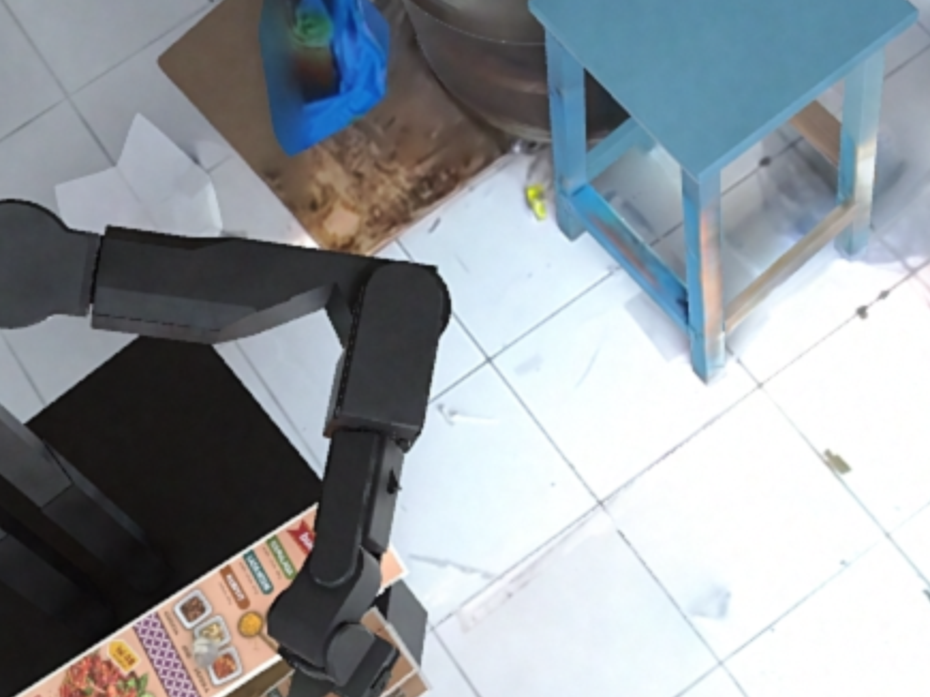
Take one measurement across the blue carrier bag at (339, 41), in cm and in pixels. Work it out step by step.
True span ~ 22.6 cm
Edge pixels: (260, 54), (388, 34)
Apparent span = sqrt((388 - 260)**2 + (54 - 34)**2) = 130 px
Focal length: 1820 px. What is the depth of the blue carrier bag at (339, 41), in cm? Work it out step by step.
Depth = focal length * true span / apparent span = 1820 * 22.6 / 130 = 316.4 cm
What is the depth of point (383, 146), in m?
3.04
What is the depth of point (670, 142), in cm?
230.1
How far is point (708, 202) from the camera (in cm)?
238.6
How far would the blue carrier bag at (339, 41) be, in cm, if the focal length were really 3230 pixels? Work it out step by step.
Depth = focal length * true span / apparent span = 3230 * 22.6 / 130 = 561.5 cm
